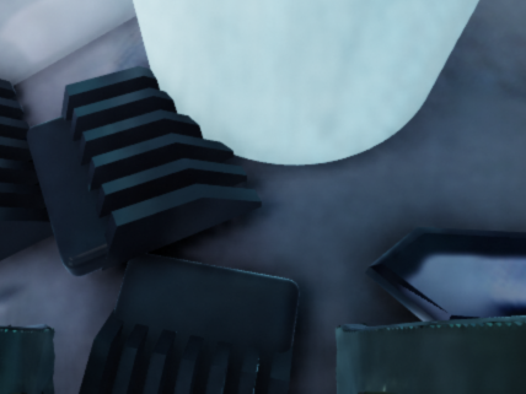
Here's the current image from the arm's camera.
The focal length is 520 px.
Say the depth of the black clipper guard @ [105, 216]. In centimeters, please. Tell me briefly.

Measured from the camera, the black clipper guard @ [105, 216] is 9.9 centimeters away.

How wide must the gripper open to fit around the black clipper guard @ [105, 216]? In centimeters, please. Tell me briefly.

Measured across, the black clipper guard @ [105, 216] comes to 3.5 centimeters.

